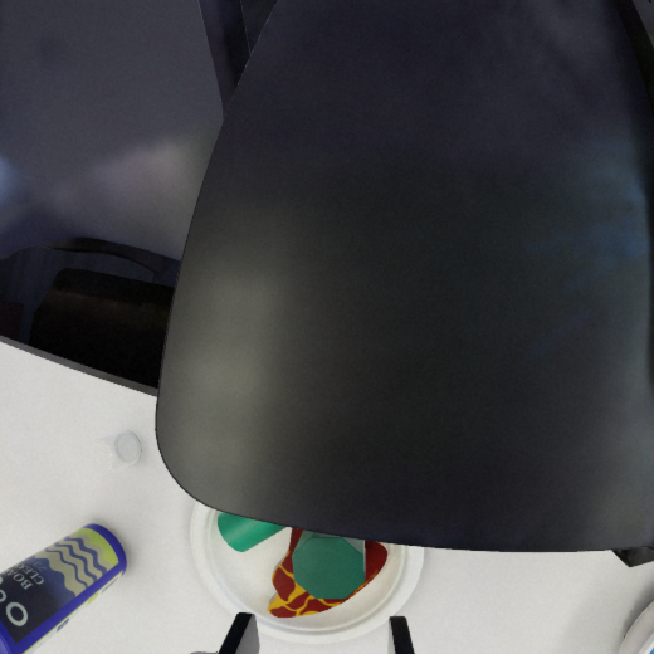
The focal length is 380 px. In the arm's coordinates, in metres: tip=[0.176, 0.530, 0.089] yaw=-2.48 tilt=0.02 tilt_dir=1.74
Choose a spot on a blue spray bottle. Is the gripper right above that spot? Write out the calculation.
Blue spray bottle: pixel (69, 585)
Spot straight below the gripper: (330, 568)
Offset right in the image ≈ -0.166 m
Offset up in the image ≈ -0.031 m
Image right, in the arm's axes = (cos(yaw), sin(yaw)) = (cos(-2.48), sin(-2.48)) = (-0.789, -0.614)
Image up, in the arm's axes = (-sin(yaw), cos(yaw)) = (0.614, -0.789)
Move = offset right * image right + offset up * image up = -0.166 * (-0.789, -0.614) + (-0.031) * (0.614, -0.789) = (0.112, 0.126) m
New position = tip + move = (0.176, 0.530) + (0.112, 0.126) = (0.288, 0.656) m
Length of the move = sqrt(0.112^2 + 0.126^2) = 0.169 m
Lined up (within 0.02 m)? 0.169 >= 0.02, so no
